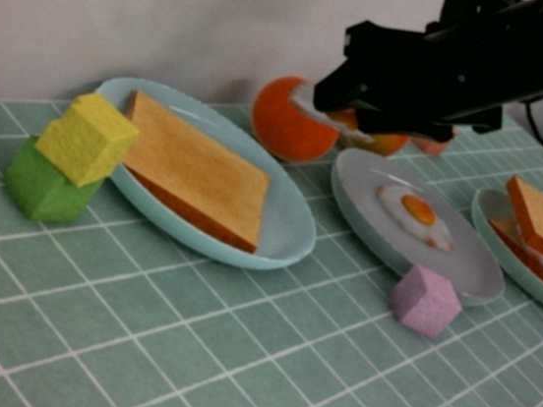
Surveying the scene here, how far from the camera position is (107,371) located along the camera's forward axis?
535mm

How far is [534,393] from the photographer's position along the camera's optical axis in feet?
2.75

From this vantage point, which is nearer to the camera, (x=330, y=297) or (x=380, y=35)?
(x=380, y=35)

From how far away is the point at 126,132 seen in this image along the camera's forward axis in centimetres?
58.4

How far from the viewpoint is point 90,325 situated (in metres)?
0.55

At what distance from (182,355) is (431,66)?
0.24m

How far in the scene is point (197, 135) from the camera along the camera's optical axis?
767 mm

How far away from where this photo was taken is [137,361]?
555mm

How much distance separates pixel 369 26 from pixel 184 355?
0.23m

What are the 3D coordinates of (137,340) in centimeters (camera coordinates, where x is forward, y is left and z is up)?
(56.9, 7.1, -7.3)

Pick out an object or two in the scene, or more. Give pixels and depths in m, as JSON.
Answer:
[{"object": "pink purple cube", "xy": [433, 298], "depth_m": 0.772}, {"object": "yellow cube", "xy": [94, 146], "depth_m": 0.569}, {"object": "green cube", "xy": [39, 176], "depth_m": 0.586}]

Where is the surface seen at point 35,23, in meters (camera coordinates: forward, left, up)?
(0.649, 0.143, 0.109)

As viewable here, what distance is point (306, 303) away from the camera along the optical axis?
71.9 centimetres

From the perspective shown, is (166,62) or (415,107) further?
(166,62)

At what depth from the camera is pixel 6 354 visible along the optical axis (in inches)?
19.62

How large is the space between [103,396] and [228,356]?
0.11m

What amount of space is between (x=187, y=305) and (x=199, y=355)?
1.63 inches

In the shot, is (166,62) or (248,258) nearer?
(248,258)
